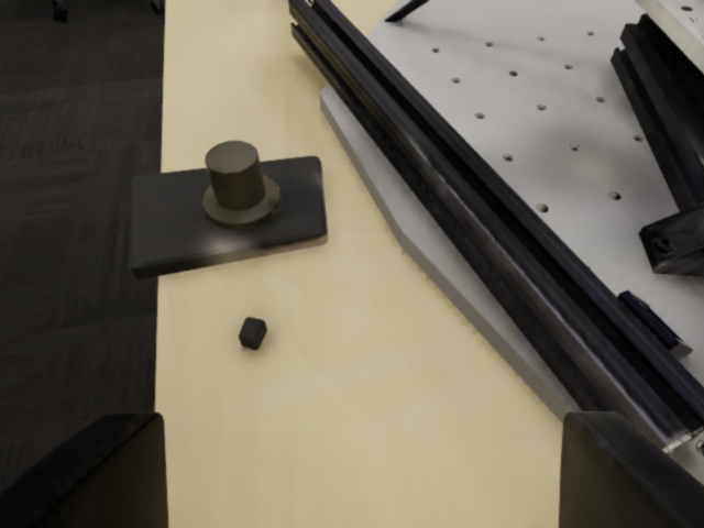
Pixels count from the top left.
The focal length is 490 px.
camera-to-spot at pixel (543, 65) distance (metres): 0.326
distance to the spot at pixel (199, 310) minus distance to the spot at pixel (303, 447) (metres): 0.038
the spot at pixel (255, 83) observed depth (metres): 0.333
distance camera to the spot at pixel (2, 369) (metres): 0.994
the spot at pixel (242, 513) depth estimate (metres): 0.164
